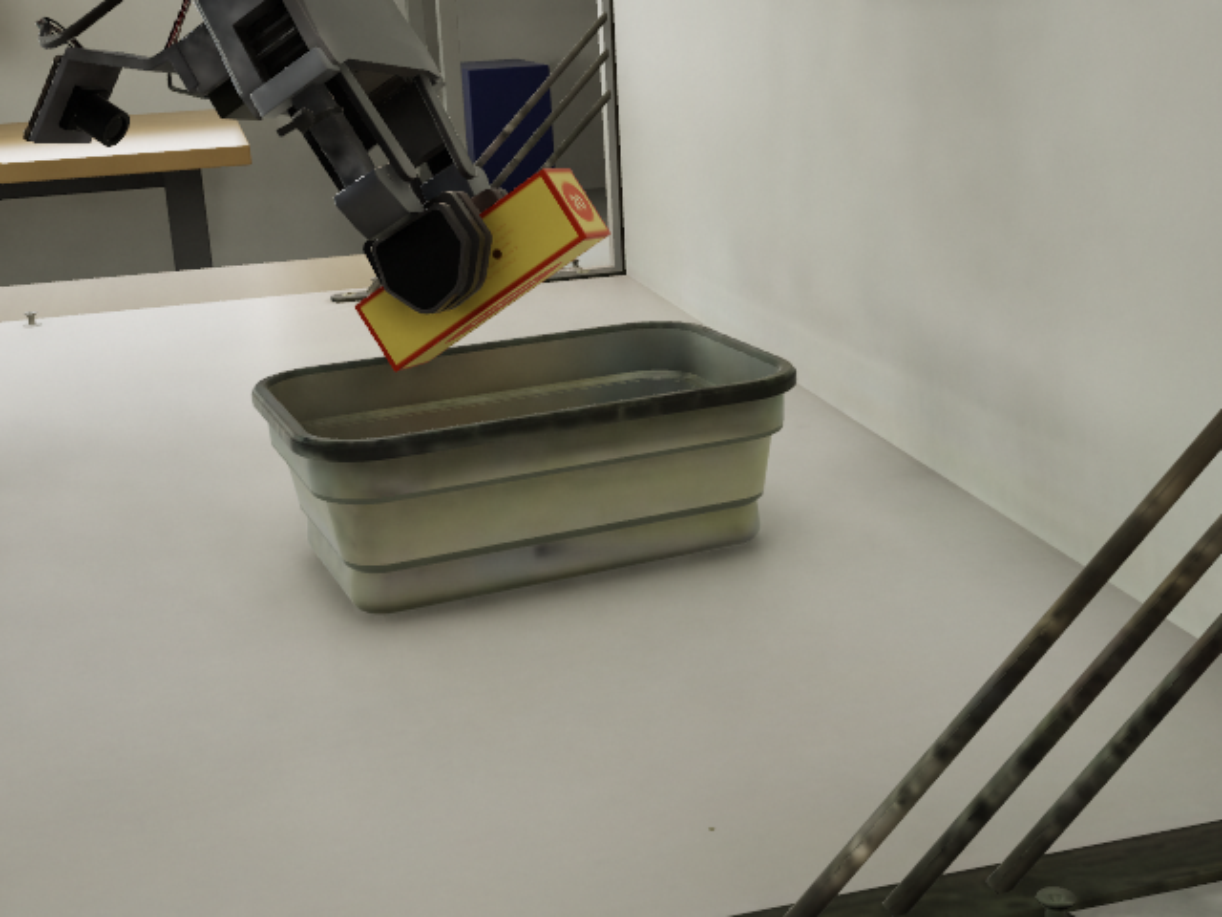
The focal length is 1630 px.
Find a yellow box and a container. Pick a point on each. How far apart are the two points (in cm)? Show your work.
Yellow box: pixel (537, 213), depth ~ 51.7 cm
Container: pixel (625, 465), depth ~ 52.4 cm
Gap across the image ~ 8.5 cm
Depth gap = 52.4 - 51.7 = 0.7 cm
Distance = sqrt(gap across the image**2 + depth gap**2) = sqrt(8.5**2 + 0.7**2) = 8.5 cm
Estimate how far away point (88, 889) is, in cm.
36.6
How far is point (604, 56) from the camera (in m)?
1.018
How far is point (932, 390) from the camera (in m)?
0.619
